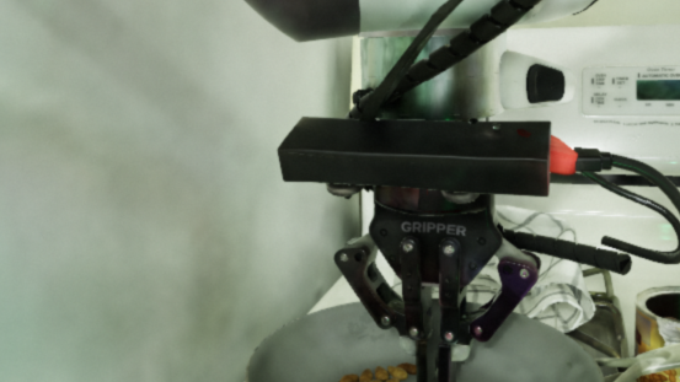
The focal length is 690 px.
Q1. Identify whichever of the surface at (44, 93) and the frying pan at (536, 380) lies farther from the camera.
a. the surface at (44, 93) b. the frying pan at (536, 380)
A1. b.

Q2. camera to the surface at (80, 133) distance pls
a. 3591 mm b. 401 mm c. 1729 mm d. 833 mm
A2. b.

Q3. Who is nearer to the camera, the surface at (155, 380) or the surface at (278, 188)?
a. the surface at (155, 380) b. the surface at (278, 188)
A3. a.

Q4. From where this photo was taken, how far away is the surface at (292, 350)?
a. 255 mm b. 472 mm
A4. b.

